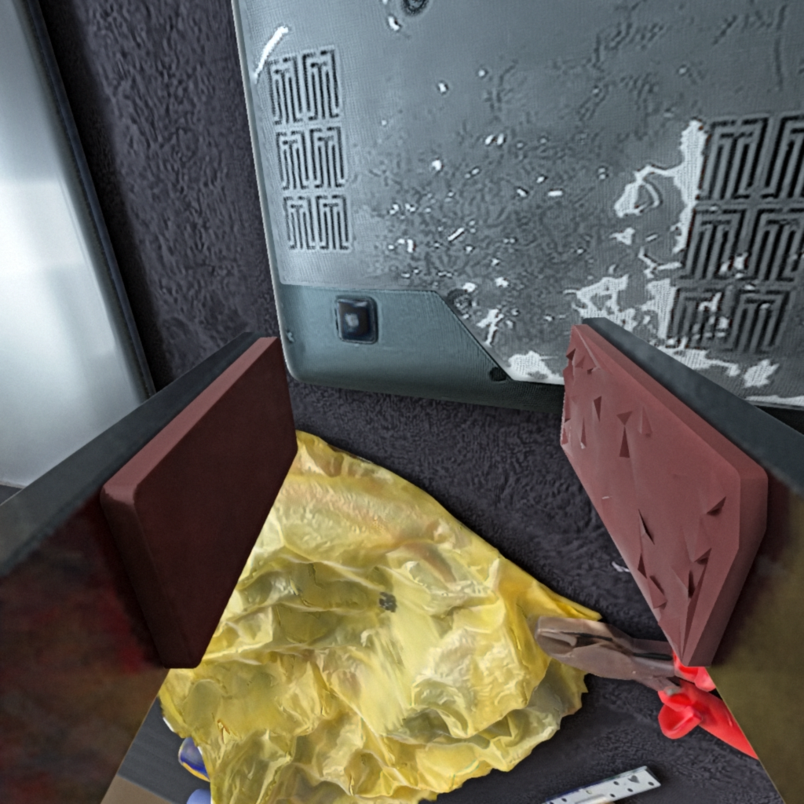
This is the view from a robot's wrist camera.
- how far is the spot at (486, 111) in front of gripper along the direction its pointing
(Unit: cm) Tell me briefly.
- Estimated 7.0 cm.
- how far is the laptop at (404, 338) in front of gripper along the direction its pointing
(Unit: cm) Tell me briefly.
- Estimated 8.0 cm.
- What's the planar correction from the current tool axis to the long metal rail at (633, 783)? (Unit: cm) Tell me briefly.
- The gripper should go 10.8 cm right and 23.6 cm down.
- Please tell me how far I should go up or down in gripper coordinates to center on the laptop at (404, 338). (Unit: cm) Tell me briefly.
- The gripper should go 1.5 cm down.
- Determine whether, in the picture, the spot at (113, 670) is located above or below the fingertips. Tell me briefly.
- In the picture, the spot at (113, 670) is below the fingertips.
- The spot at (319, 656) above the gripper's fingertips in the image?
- No.
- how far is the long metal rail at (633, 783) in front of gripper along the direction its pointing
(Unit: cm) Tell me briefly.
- Estimated 6.4 cm.
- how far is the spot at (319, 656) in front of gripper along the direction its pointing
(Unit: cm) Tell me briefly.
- Estimated 11.6 cm.
